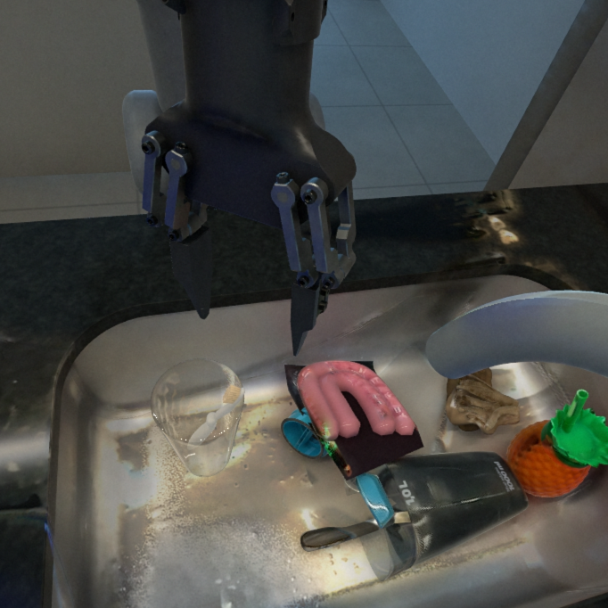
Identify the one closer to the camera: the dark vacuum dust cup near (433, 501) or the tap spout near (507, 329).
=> the tap spout
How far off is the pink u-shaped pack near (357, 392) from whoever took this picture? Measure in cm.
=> 55.9 centimeters
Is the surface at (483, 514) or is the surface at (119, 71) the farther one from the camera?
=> the surface at (119, 71)
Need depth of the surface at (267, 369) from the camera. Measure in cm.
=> 59.5 centimeters
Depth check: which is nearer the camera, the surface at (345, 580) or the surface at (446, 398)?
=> the surface at (345, 580)
